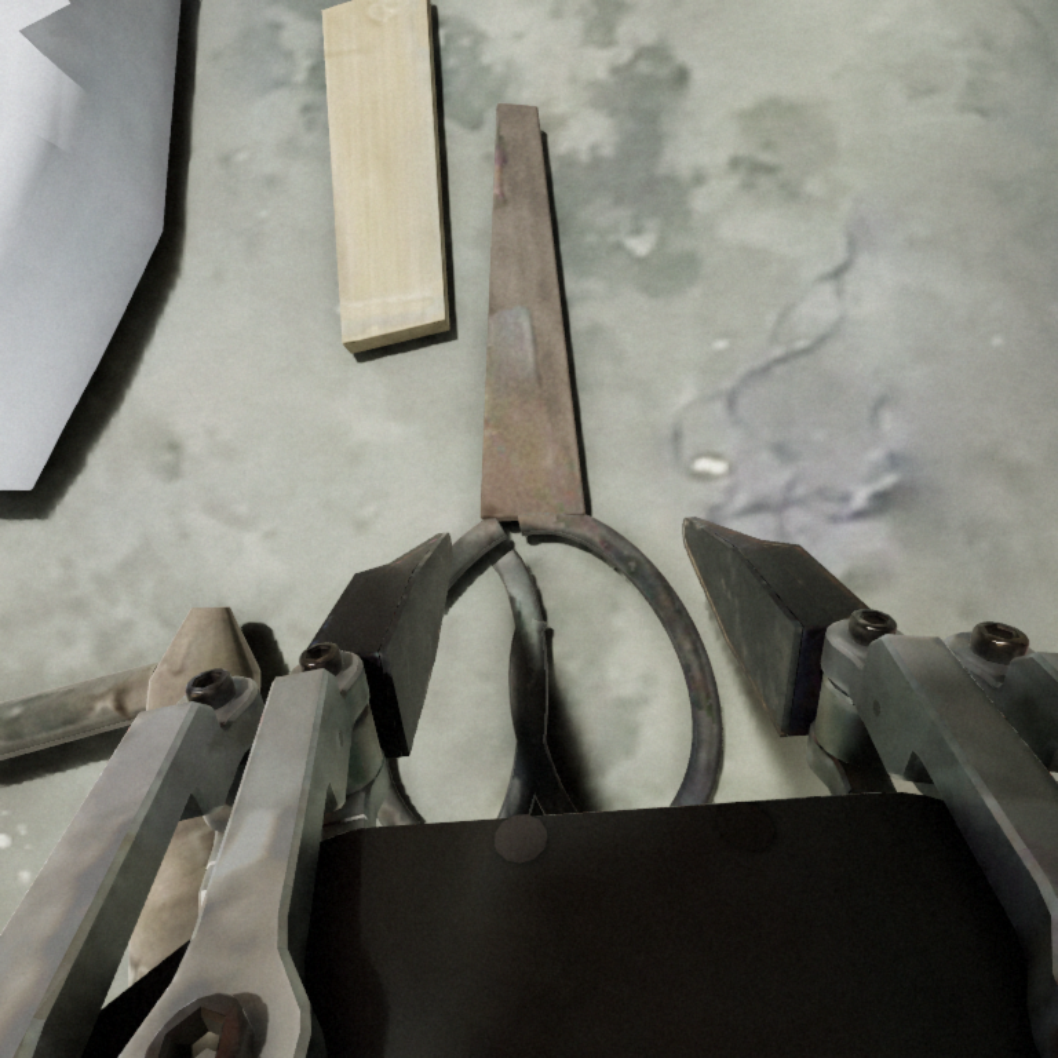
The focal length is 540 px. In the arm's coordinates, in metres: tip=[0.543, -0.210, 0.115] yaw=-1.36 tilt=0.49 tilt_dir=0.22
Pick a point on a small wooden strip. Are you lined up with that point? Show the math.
Small wooden strip: pixel (396, 289)
Where the gripper would land: (562, 541)
Error right in the picture ≈ -0.048 m
Error up in the picture ≈ 0.086 m
Picture right, in the arm's axes = (cos(yaw), sin(yaw)) = (cos(-1.36), sin(-1.36)) = (0.209, -0.978)
Picture up, in the arm's axes = (-sin(yaw), cos(yaw)) = (0.978, 0.209)
Move = error right × picture right + error up × picture up = -0.048 × (0.209, -0.978) + 0.086 × (0.978, 0.209) = (0.074, 0.065) m
Goal = tip + move = (0.543, -0.210) + (0.074, 0.065) = (0.617, -0.145) m
Length of the move = √(0.074² + 0.065²) = 0.098 m
Lined up (within 0.02 m)? 0.098 ≥ 0.02, so no
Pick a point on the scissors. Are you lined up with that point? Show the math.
Scissors: pixel (533, 445)
Where the gripper would land: (562, 541)
Error right in the picture ≈ -0.007 m
Error up in the picture ≈ 0.030 m
Picture right, in the arm's axes = (cos(yaw), sin(yaw)) = (cos(-1.36), sin(-1.36)) = (0.209, -0.978)
Picture up, in the arm's axes = (-sin(yaw), cos(yaw)) = (0.978, 0.209)
Move = error right × picture right + error up × picture up = -0.007 × (0.209, -0.978) + 0.030 × (0.978, 0.209) = (0.028, 0.013) m
Goal = tip + move = (0.543, -0.210) + (0.028, 0.013) = (0.571, -0.197) m
Length of the move = √(0.028² + 0.013²) = 0.031 m
Lined up (within 0.02 m)? 0.031 ≥ 0.02, so no
